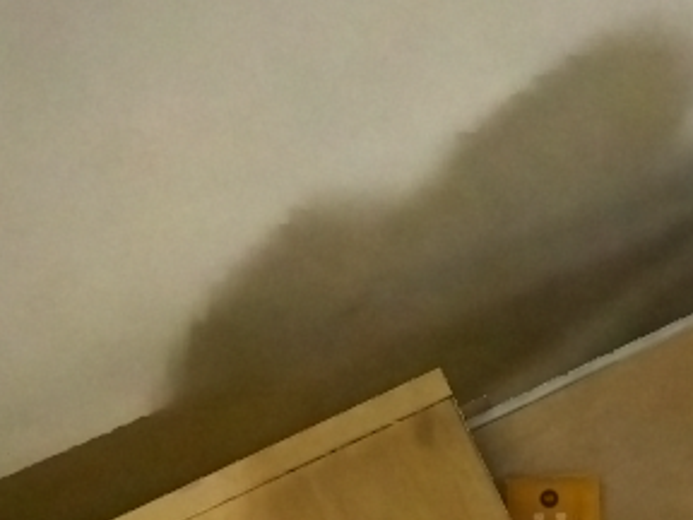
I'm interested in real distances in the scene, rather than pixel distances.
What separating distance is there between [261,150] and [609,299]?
1.336ft

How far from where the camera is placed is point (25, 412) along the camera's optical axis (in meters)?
0.677

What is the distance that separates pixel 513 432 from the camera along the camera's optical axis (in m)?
0.608

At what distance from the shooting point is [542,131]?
59.0 cm

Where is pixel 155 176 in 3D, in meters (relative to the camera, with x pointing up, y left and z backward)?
(0.037, 0.087, -0.516)

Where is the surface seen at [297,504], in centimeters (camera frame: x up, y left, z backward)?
(-13.2, 2.6, -58.0)

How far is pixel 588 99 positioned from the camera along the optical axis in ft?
1.894

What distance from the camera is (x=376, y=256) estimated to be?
65.1 centimetres

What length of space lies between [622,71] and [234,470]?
0.972 feet

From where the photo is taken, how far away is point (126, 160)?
49.9cm

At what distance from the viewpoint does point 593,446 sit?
0.594 metres

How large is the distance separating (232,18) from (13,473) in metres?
0.426

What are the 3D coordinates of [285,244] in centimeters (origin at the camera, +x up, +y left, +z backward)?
(0.8, 3.3, -60.5)

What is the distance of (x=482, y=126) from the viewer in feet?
1.859

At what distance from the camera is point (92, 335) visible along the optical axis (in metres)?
0.623
